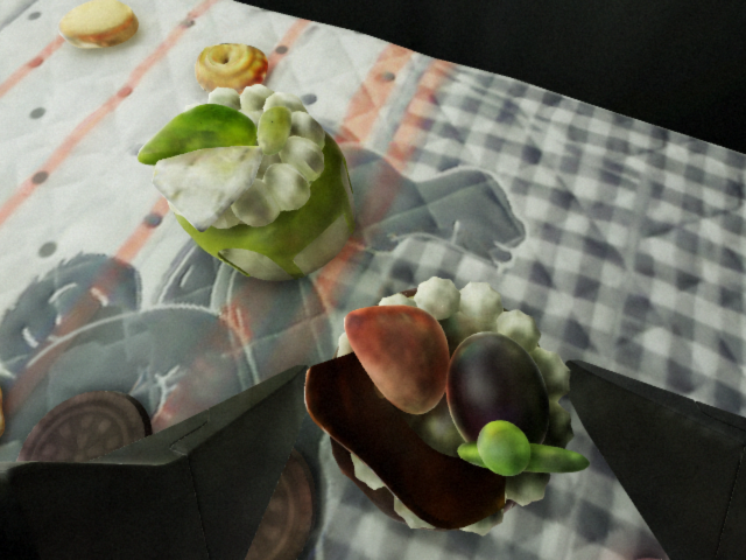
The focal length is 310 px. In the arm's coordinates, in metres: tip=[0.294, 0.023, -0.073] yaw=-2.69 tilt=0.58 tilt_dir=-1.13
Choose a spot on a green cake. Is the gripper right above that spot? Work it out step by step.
Green cake: pixel (301, 207)
Where the gripper would land: (432, 379)
Offset right in the picture ~ -0.047 m
Offset up in the picture ~ 0.057 m
Picture right, in the arm's axes = (cos(yaw), sin(yaw)) = (cos(-2.69), sin(-2.69)) = (-0.900, -0.436)
Picture up, in the arm's axes = (-sin(yaw), cos(yaw)) = (0.436, -0.900)
Move = offset right * picture right + offset up * picture up = -0.047 * (-0.900, -0.436) + 0.057 * (0.436, -0.900) = (0.067, -0.031) m
Goal = tip + move = (0.294, 0.023) + (0.067, -0.031) = (0.361, -0.008) m
Length of the move = sqrt(0.067**2 + (-0.031)**2) = 0.074 m
Lined up (within 0.02 m)? 0.074 >= 0.02, so no
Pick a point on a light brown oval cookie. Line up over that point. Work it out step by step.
Light brown oval cookie: pixel (105, 18)
Where the gripper would land: (432, 379)
Offset right in the picture ~ -0.190 m
Offset up in the picture ~ 0.212 m
Picture right, in the arm's axes = (cos(yaw), sin(yaw)) = (cos(-2.69), sin(-2.69)) = (-0.900, -0.436)
Picture up, in the arm's axes = (-sin(yaw), cos(yaw)) = (0.436, -0.900)
Move = offset right * picture right + offset up * picture up = -0.190 * (-0.900, -0.436) + 0.212 * (0.436, -0.900) = (0.263, -0.108) m
Goal = tip + move = (0.294, 0.023) + (0.263, -0.108) = (0.557, -0.085) m
Length of the move = sqrt(0.263**2 + (-0.108)**2) = 0.284 m
Lined up to begin with (within 0.02 m)? 0.284 >= 0.02, so no
